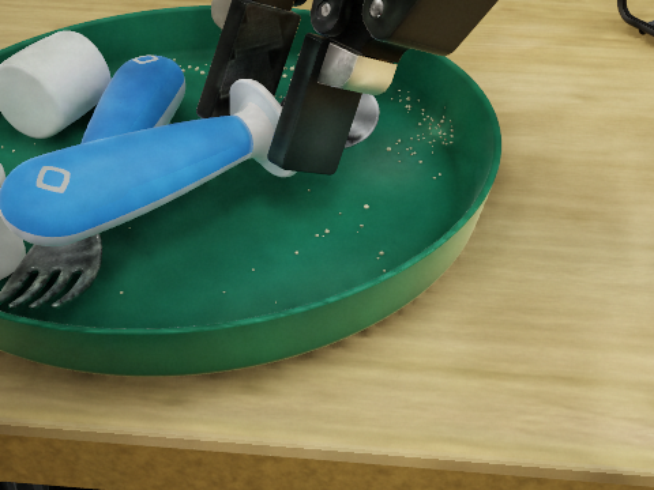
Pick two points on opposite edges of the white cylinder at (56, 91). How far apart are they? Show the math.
Actual size ≈ 2.8 cm
Edges: (27, 47), (76, 121)
Apparent size = sqrt((76 - 27)^2 + (121 - 47)^2) = 89 px
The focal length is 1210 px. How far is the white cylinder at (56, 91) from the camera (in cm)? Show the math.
Distance from the camera = focal length * actual size / apparent size = 1210 * 2.8 / 89 = 38.1 cm
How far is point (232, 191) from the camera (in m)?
0.372
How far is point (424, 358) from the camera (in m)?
0.317
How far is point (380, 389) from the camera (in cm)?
30.7
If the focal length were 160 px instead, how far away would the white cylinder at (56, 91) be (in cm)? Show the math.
Distance from the camera = focal length * actual size / apparent size = 160 * 2.8 / 89 = 5.0 cm
